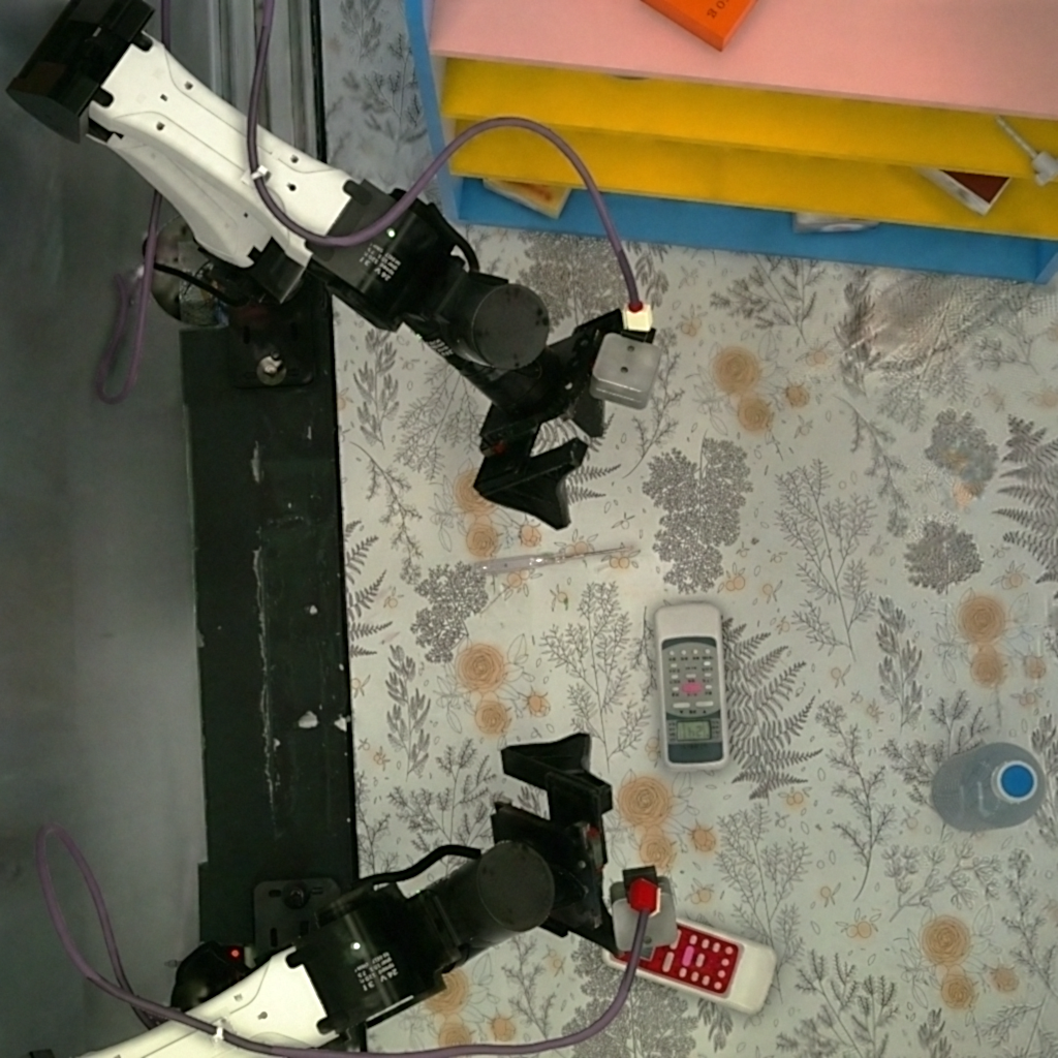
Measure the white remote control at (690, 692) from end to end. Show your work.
True size ≈ 13.6 cm
Endpoints: (685, 603), (696, 770)
Apparent size = sqrt((696 - 685)^2 + (770 - 603)^2) = 167 px
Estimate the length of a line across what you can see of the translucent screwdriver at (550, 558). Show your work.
True size ≈ 13.4 cm
Endpoints: (474, 569), (636, 547)
Apparent size = sqrt((636 - 474)^2 + (569 - 547)^2) = 163 px
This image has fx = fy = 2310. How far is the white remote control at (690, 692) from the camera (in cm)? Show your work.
Distance from the camera = focal length * true size / apparent size = 2310 * 13.6 / 167 = 188.1 cm
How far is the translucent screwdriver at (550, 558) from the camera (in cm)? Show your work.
Distance from the camera = focal length * true size / apparent size = 2310 * 13.4 / 163 = 189.9 cm
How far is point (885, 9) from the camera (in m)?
1.549
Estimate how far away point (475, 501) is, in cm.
191.6
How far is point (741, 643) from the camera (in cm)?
189.4
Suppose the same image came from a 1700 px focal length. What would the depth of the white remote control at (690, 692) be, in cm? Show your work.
Distance from the camera = focal length * true size / apparent size = 1700 * 13.6 / 167 = 138.4 cm
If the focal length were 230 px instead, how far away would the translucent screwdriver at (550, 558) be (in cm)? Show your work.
Distance from the camera = focal length * true size / apparent size = 230 * 13.4 / 163 = 18.9 cm
